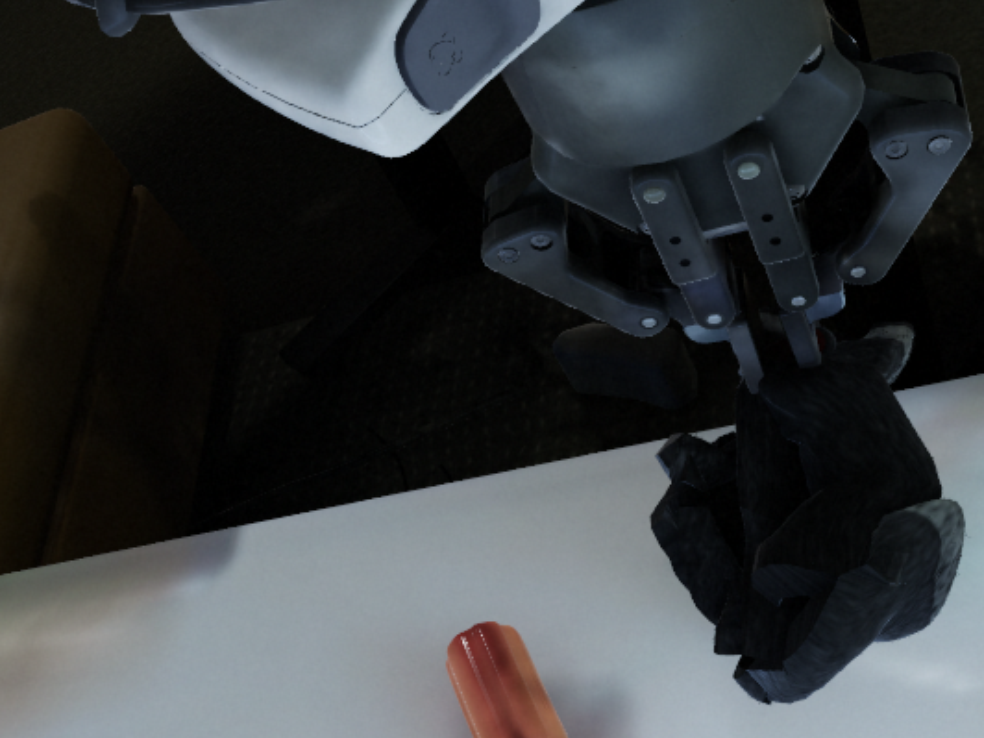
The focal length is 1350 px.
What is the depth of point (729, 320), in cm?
38.7
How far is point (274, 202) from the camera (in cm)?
218.1
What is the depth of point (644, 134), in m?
0.294
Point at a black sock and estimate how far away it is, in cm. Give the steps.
Pixel: (803, 542)
Edges: (763, 352), (845, 667)
Apparent size = √((845 − 763)² + (667 − 352)²) = 325 px
Physical size ≈ 10.1 cm
Depth = focal length × physical size ÷ apparent size = 1350 × 10.1 ÷ 325 = 42.0 cm
